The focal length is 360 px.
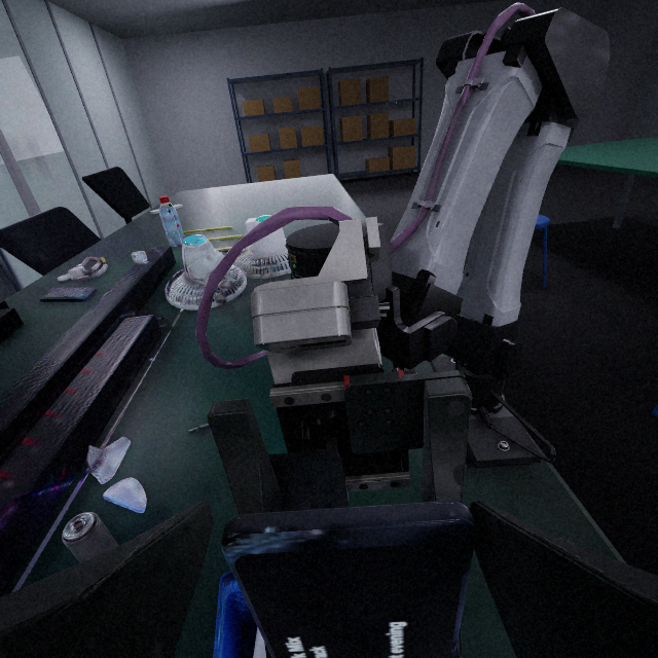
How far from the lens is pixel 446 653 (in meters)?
0.15

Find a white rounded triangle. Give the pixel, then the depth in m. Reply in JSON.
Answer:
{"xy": [122, 495], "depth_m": 0.445}

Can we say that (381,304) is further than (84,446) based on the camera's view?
No

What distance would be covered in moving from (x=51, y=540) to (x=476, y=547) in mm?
491

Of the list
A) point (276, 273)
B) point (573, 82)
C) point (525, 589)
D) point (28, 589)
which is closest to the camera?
point (28, 589)

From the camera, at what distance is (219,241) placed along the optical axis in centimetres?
144.5

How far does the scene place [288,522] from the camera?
110mm

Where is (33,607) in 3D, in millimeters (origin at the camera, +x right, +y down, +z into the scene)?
(-45, 43, 55)

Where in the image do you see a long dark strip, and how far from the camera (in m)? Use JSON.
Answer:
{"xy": [25, 471], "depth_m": 0.429}

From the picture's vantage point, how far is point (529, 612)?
8.7 cm

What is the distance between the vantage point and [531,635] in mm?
86

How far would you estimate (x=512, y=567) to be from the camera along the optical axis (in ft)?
0.31

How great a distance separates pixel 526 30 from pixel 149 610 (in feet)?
1.22

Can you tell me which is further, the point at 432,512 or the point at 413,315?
the point at 413,315

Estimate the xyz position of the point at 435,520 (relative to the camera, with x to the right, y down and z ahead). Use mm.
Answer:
(31, 57, 106)

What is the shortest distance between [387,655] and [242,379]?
0.51 metres

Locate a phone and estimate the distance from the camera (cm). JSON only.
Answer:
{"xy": [84, 294], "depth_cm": 104.6}

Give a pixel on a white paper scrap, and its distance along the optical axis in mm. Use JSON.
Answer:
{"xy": [107, 461], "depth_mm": 489}

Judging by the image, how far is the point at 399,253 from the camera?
309 millimetres

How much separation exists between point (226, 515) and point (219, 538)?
2.6 centimetres

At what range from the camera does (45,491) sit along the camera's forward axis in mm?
427
